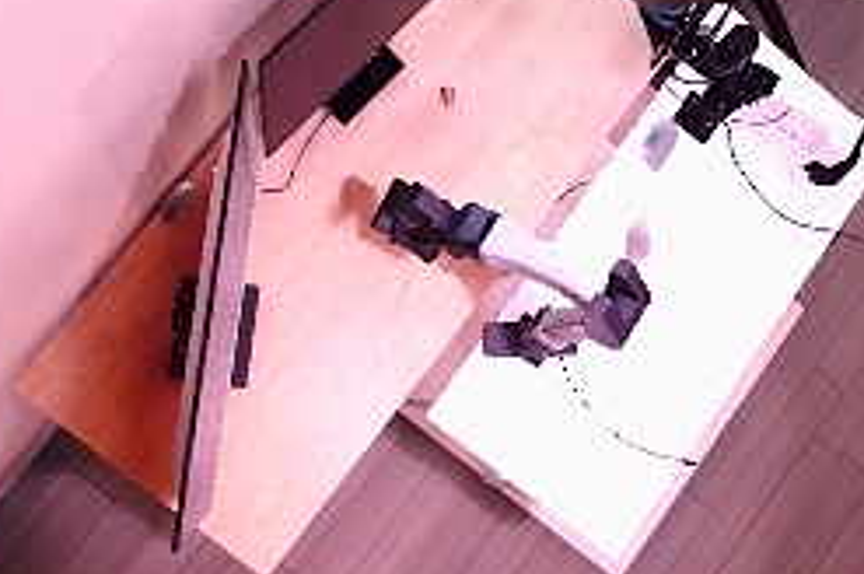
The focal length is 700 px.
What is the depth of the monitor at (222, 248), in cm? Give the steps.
Actual size ≈ 60.4 cm
Edges: (180, 548), (248, 74)
Apparent size = sqrt((248 - 180)^2 + (548 - 74)^2) = 479 px
Distance = focal length * actual size / apparent size = 700 * 60.4 / 479 = 88.3 cm
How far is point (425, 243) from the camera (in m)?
1.174
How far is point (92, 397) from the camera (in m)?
1.306
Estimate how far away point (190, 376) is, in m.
0.929
